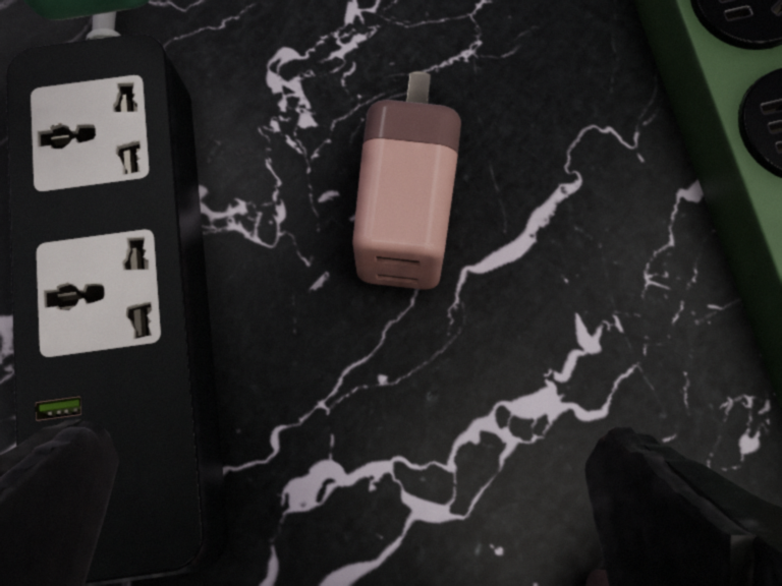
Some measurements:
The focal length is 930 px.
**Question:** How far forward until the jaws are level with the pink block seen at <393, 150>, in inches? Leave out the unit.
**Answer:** 4.9

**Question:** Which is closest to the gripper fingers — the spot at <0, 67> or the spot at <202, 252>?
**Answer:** spot at <202, 252>

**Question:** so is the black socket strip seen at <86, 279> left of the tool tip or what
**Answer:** yes

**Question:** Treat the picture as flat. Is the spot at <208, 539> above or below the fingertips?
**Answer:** below

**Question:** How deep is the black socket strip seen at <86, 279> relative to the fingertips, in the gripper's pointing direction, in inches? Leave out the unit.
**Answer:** 3.9

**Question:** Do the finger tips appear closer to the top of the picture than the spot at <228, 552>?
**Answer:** yes

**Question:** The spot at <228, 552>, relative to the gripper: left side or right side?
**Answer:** left

